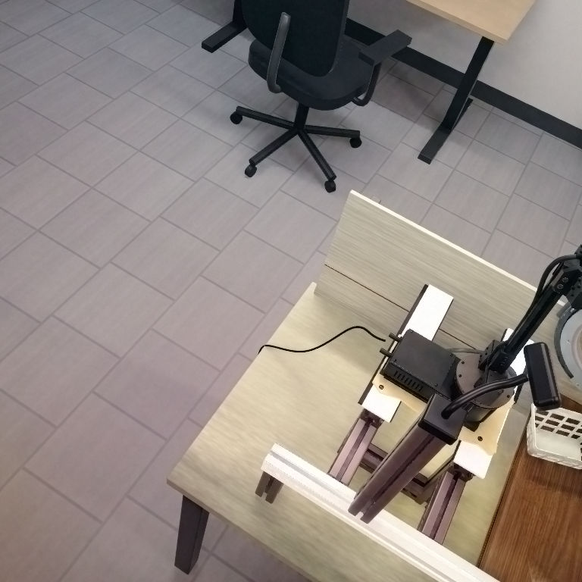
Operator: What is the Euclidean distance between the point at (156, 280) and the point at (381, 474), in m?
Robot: About 1.61 metres.
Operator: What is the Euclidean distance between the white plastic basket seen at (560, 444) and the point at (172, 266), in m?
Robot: About 1.58 metres.
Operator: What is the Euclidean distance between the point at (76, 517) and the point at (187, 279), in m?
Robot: About 0.93 metres.
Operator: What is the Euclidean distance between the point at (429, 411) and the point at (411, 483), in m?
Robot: About 0.51 metres.
